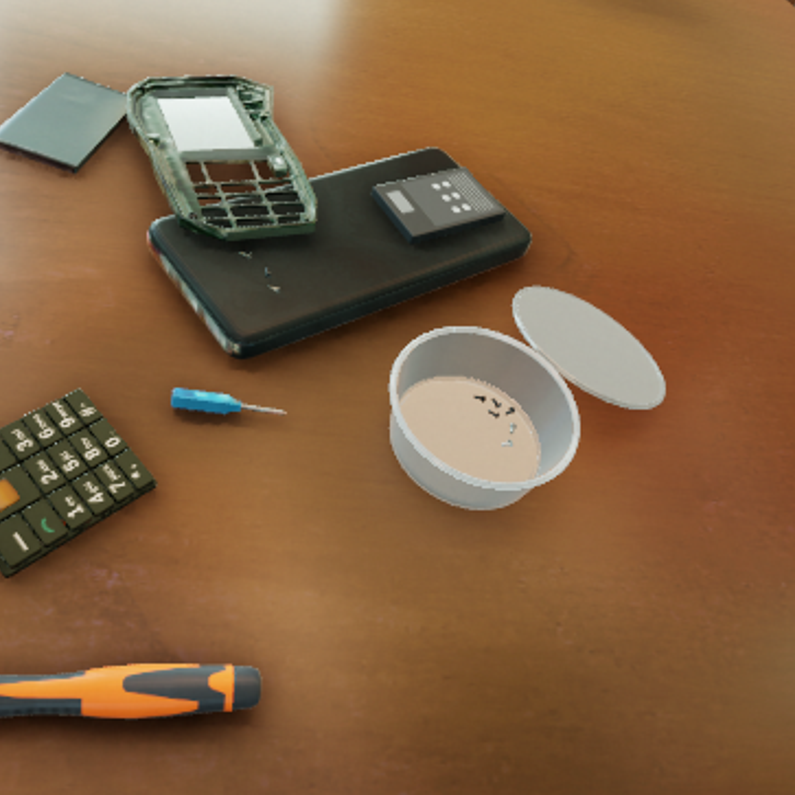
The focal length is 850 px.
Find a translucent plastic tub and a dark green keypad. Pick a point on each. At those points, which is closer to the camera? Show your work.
Translucent plastic tub: pixel (443, 454), depth ≈ 31.4 cm
Dark green keypad: pixel (68, 443), depth ≈ 28.6 cm
Compare the depths: 28.6 < 31.4
Answer: dark green keypad
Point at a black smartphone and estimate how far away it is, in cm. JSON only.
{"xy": [314, 301], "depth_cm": 33.8}
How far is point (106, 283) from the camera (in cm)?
34.0
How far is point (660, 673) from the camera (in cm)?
27.8
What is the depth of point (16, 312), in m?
0.321
